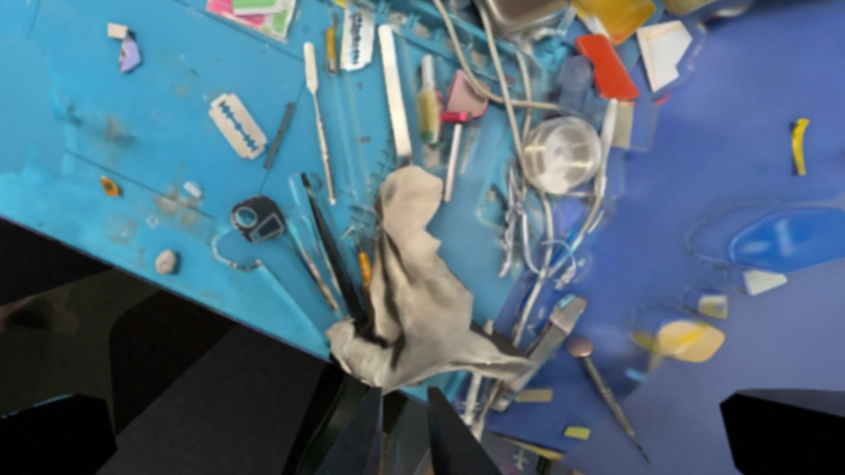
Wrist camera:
camera to the white cables at (x=548, y=223) distance pls

About 6.8 in.

does the tool need to go right to center on the blue mat at (x=34, y=34)

no

How much do the fingers need to go left or right to get in line with the white cables at (x=548, y=223)?

Close to 3.7 in to the right.

how far to strafe and how far to raise or lower to aim at the point at (x=463, y=164)

1.6 in to the right and 3.5 in up should do it.

How far is the blue mat at (x=34, y=34) in front of your fingers, counting only the direction they point?

3.5 in forward.

Gripper-to-point at (x=407, y=234) alignment offset, please.

Approximately 0.1 in to the right and 2.0 in up.

